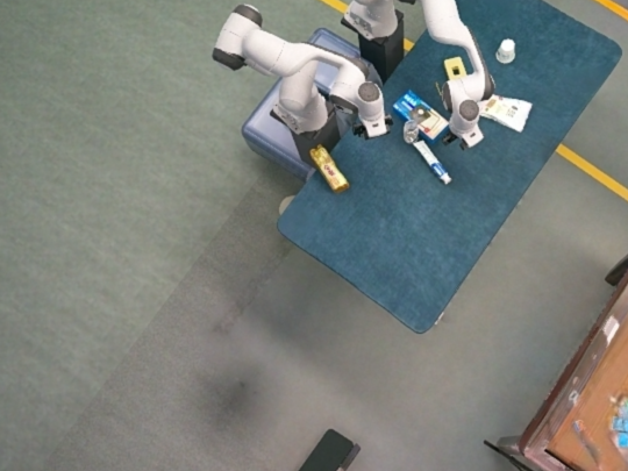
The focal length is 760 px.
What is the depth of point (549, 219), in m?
3.688
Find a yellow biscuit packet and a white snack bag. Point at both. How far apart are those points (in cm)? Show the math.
Yellow biscuit packet: pixel (321, 156), depth ≈ 297.6 cm
White snack bag: pixel (497, 109), depth ≈ 301.6 cm
Offset in the image plane ≈ 71.5 cm
Depth offset = 301.6 − 297.6 = 4.0 cm
Total distance = √(offset in the image plane² + depth offset²) = √(71.5² + 4.0²) = 71.6 cm
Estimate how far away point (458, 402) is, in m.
3.462
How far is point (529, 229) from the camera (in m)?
3.678
